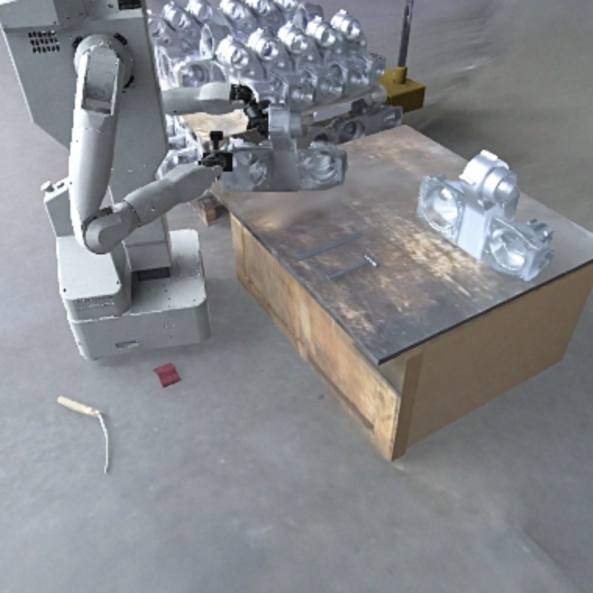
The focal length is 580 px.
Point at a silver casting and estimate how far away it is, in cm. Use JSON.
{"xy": [515, 247], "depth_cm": 179.0}
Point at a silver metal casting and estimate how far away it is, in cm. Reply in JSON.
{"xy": [286, 164], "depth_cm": 211.5}
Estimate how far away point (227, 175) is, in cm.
216.2
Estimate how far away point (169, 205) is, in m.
1.78
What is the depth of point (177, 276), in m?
2.24
